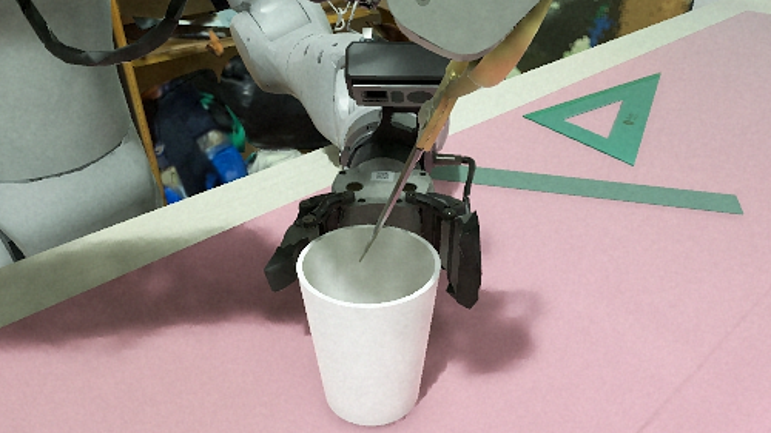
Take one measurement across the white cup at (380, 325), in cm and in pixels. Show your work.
Physical size ≈ 7.3 cm
Opposite edges: (306, 313), (428, 334)
Apparent size = √((428 − 306)² + (334 − 313)²) = 124 px
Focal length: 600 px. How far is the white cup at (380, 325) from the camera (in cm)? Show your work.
Depth = focal length × physical size / apparent size = 600 × 7.3 / 124 = 35.3 cm
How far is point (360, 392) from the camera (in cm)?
36.6
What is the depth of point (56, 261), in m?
0.544
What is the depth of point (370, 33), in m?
0.387
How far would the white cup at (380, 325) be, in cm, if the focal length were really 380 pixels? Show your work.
Depth = focal length × physical size / apparent size = 380 × 7.3 / 124 = 22.4 cm
